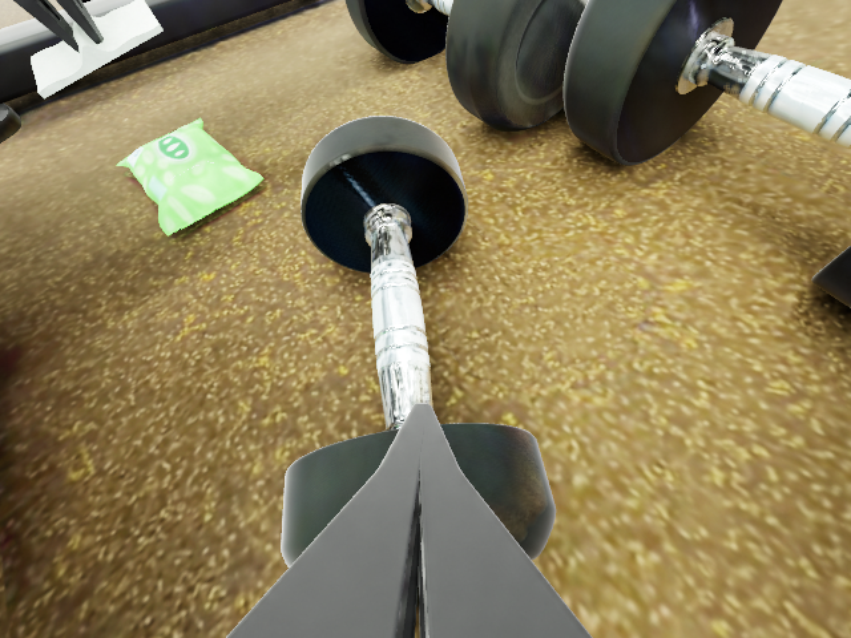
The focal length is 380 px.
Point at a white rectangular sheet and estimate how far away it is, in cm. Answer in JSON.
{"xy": [132, 33], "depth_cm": 21.9}
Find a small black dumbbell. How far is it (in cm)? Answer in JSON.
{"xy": [382, 206], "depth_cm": 24.3}
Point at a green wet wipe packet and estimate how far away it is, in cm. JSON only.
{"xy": [174, 165], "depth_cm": 34.4}
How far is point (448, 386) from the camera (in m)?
0.25
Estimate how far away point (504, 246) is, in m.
0.30
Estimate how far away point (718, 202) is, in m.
0.31
